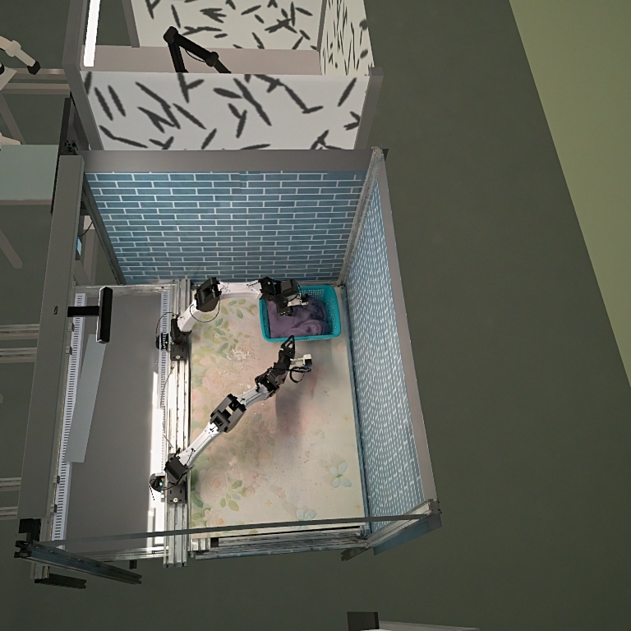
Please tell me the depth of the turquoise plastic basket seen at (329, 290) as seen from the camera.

9.3 feet

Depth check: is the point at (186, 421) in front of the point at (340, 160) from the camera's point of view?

No

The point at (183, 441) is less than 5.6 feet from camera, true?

No

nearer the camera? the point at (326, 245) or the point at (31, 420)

The point at (31, 420)

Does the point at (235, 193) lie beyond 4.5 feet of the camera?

Yes

